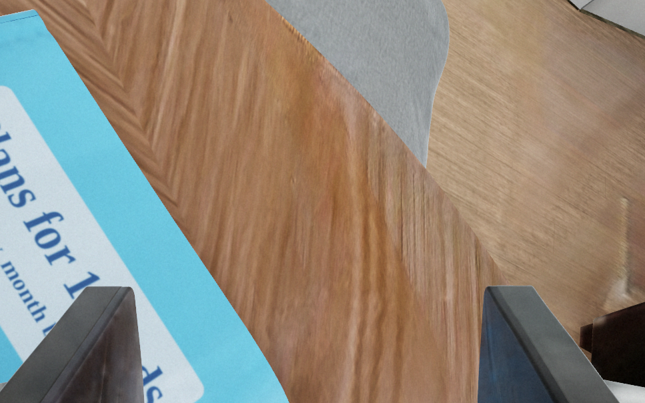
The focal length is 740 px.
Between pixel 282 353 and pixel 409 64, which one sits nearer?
pixel 282 353

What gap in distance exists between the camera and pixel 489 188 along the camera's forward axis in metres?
1.922

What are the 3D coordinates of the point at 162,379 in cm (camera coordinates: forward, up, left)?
(21.5, -5.2, 4.6)

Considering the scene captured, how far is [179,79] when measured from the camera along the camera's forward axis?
1.024ft

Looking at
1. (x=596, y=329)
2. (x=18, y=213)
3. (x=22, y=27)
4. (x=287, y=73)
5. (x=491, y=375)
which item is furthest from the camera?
(x=596, y=329)

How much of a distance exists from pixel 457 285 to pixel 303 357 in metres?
0.102

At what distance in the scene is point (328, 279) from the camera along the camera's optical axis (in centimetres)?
31.4

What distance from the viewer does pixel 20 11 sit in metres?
0.281

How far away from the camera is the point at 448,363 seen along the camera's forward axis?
1.096 ft

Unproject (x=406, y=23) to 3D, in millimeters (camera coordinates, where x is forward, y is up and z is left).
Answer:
(1233, 296, -140)

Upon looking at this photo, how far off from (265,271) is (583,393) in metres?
0.225

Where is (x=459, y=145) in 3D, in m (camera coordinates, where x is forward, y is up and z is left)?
(1.925, 0.146, -0.356)

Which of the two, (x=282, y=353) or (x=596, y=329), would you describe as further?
(x=596, y=329)

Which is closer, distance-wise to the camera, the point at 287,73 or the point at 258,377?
the point at 258,377

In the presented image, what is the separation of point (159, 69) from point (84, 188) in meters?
0.094

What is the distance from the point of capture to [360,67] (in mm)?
1117

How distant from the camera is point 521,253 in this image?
1.890 m

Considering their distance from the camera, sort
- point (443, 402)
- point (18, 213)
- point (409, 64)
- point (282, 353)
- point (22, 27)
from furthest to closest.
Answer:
point (409, 64) > point (443, 402) > point (282, 353) > point (22, 27) > point (18, 213)

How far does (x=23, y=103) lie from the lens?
23.0 cm

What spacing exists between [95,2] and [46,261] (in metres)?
0.135

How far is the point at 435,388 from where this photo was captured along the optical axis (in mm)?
324

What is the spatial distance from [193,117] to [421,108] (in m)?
0.972

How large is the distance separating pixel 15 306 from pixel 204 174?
0.364 feet
